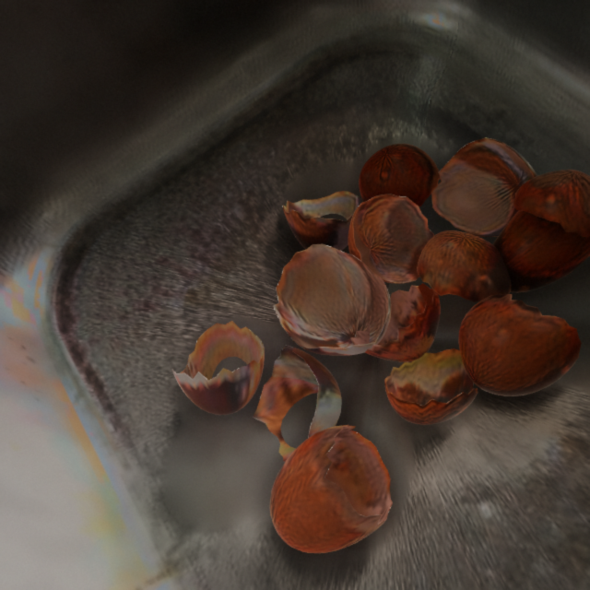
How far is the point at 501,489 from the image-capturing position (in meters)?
0.240

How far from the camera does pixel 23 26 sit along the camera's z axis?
27.2 centimetres

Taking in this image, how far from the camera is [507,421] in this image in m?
0.250

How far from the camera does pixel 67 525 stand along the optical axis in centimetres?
22.9

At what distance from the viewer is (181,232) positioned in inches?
13.11

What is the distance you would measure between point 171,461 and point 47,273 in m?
0.137

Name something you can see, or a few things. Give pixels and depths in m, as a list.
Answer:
- eggshell (231, 387): 0.257 m

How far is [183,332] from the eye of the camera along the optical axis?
30.6cm

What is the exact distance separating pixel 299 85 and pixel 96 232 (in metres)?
0.151

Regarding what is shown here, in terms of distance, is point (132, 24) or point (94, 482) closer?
point (94, 482)

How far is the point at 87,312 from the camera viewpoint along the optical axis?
326 mm

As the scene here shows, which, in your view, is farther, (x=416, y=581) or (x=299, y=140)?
(x=299, y=140)

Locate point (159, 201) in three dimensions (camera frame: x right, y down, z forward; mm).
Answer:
(-80, -55, 345)

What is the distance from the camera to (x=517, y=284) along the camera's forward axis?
0.844 ft

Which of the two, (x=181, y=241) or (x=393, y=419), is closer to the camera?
(x=393, y=419)

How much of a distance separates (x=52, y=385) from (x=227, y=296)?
9.8cm

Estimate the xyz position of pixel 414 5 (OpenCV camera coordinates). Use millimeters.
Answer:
(69, -166, 335)

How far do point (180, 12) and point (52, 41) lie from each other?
6.7 cm
